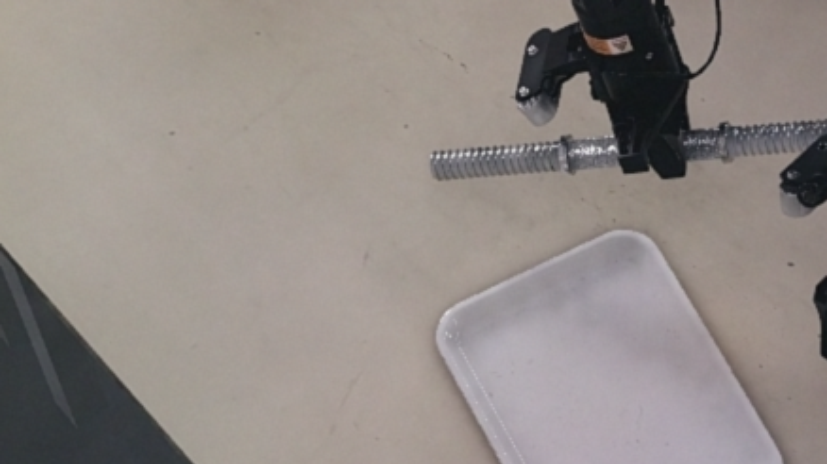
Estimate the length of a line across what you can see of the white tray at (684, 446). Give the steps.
Real span ≈ 19.8 cm
Opposite edges: (500, 462), (715, 344)
Span in the image = sqrt((715 - 500)^2 + (462 - 344)^2) = 245 px
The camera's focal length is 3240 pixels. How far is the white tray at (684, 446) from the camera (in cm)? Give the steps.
Distance from the camera = focal length * real span / span in the image = 3240 * 19.8 / 245 = 261.8 cm
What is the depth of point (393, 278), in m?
2.631
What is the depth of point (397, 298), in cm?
262.4
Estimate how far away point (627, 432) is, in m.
2.570
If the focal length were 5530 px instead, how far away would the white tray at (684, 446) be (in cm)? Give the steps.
Distance from the camera = focal length * real span / span in the image = 5530 * 19.8 / 245 = 446.9 cm
